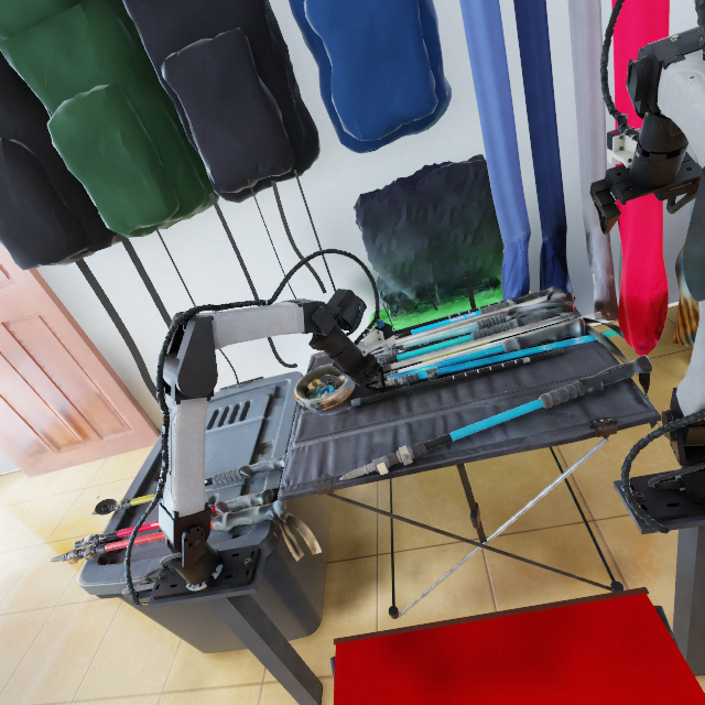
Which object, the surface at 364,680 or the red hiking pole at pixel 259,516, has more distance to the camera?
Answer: red hiking pole at pixel 259,516
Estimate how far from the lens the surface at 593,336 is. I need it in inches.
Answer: 37.0
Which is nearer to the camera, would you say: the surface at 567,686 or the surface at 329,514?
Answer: surface at 567,686
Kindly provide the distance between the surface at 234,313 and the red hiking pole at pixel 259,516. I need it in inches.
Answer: 18.1
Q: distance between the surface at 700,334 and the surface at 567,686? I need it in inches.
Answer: 19.6
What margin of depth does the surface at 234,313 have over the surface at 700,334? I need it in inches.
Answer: 9.2
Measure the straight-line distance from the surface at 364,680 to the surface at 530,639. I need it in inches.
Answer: 10.2
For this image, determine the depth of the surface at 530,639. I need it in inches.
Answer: 25.0
